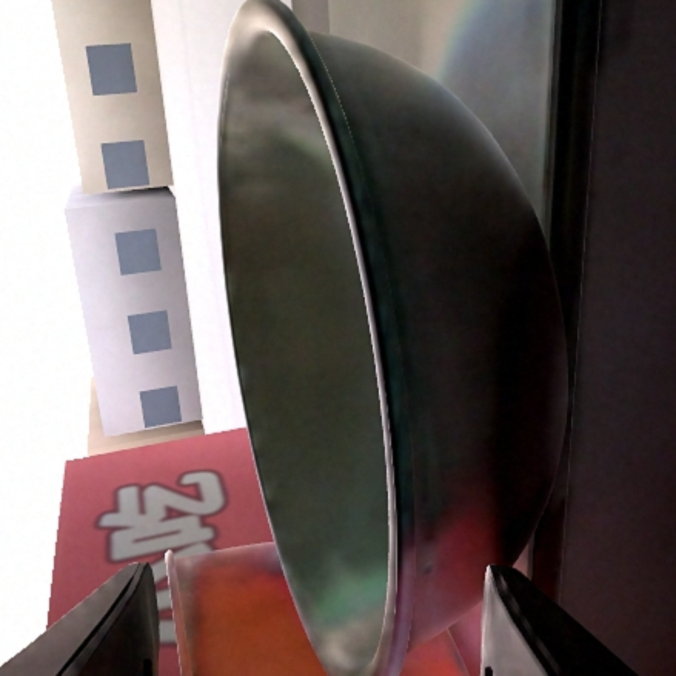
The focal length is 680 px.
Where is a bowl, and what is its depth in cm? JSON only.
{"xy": [379, 294], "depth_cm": 11.1}
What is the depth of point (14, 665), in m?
0.066
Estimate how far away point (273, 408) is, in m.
0.285
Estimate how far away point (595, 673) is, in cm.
6.4
